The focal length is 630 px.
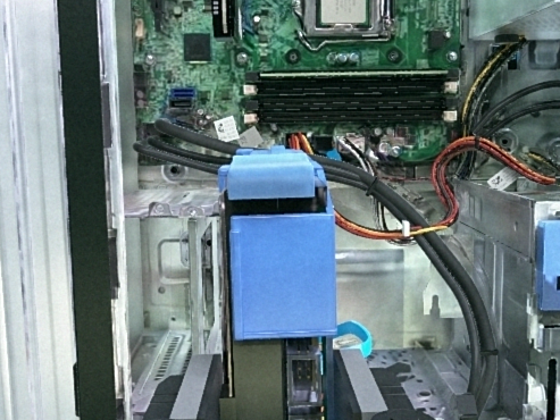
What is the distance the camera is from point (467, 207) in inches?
18.38

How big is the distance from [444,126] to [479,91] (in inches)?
1.56

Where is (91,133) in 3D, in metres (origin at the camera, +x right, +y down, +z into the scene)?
(-0.098, -0.040, 0.329)

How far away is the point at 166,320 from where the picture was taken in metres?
0.510

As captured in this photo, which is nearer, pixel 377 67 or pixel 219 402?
pixel 219 402

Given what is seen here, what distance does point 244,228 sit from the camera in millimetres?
134

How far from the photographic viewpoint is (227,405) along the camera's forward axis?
14.2cm

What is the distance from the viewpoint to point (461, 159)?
1.567 feet

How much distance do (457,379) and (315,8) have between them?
286mm

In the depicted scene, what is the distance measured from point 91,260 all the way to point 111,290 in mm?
21

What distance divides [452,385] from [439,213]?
0.133 m

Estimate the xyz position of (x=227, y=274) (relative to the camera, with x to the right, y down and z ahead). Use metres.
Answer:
(-0.011, 0.014, 0.139)

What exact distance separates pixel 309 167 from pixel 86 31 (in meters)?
0.238

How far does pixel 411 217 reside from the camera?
1.372 ft

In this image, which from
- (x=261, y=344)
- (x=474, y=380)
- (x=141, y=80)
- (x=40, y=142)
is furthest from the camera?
(x=40, y=142)

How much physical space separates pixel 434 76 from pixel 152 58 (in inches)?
8.31

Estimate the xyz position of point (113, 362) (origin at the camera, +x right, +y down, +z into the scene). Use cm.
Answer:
(-9.1, 8.3, 34.6)

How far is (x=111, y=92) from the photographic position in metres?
0.331

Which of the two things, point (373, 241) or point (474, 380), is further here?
point (373, 241)

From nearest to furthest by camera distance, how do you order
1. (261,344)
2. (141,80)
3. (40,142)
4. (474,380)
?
(261,344) < (474,380) < (141,80) < (40,142)

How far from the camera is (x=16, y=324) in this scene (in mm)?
521

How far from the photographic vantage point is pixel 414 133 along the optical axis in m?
0.485

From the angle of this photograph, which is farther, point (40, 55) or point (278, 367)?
point (40, 55)
